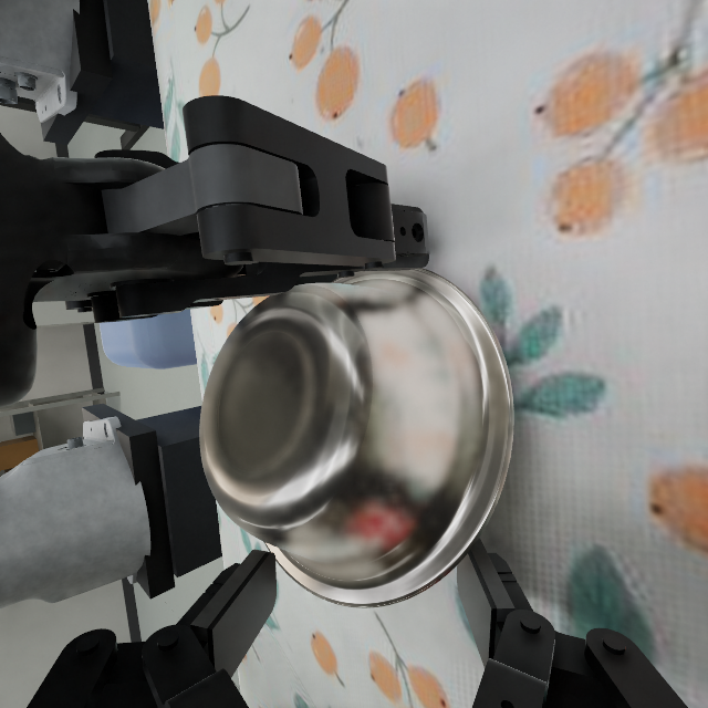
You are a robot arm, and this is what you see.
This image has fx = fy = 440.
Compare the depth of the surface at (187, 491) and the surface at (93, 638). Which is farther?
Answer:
The surface at (187, 491)
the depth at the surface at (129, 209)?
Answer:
8.5 centimetres
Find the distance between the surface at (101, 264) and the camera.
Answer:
8.5 centimetres
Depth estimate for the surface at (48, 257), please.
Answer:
7.9 centimetres
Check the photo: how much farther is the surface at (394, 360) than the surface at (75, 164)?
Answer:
4.4 centimetres
